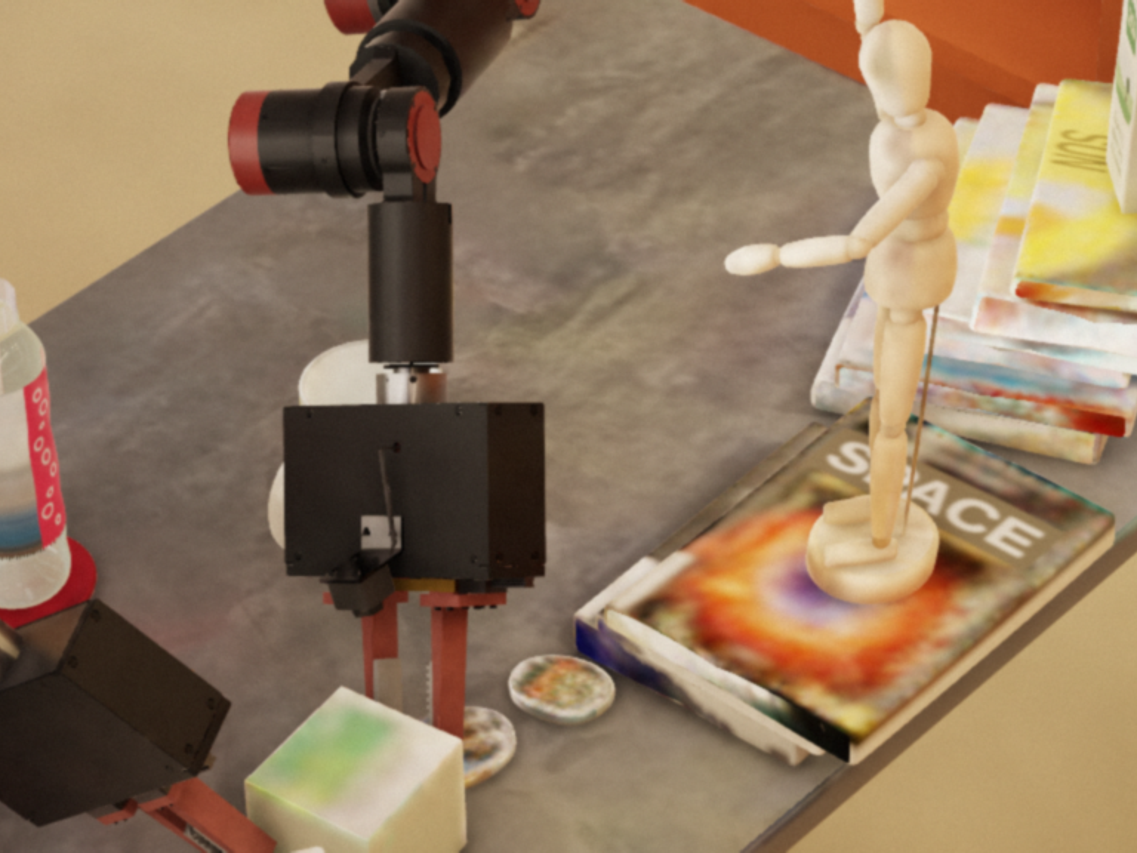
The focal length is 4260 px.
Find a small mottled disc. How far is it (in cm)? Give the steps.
Location: (557, 699)
Opposite edges: (509, 685), (614, 695)
Span in the image = sqrt((614 - 509)**2 + (695 - 685)**2) = 105 px
Physical span ~ 5.5 cm
Distance = focal length * physical span / span in the image = 4260 * 5.5 / 105 = 223.1 cm
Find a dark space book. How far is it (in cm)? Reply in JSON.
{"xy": [1019, 536], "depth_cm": 225.1}
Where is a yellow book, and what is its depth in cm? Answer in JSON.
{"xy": [1078, 213], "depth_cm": 237.2}
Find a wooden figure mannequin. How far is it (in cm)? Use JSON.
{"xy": [844, 545], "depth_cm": 220.2}
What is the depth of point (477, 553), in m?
2.092
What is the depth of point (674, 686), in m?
2.216
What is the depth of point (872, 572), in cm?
220.1
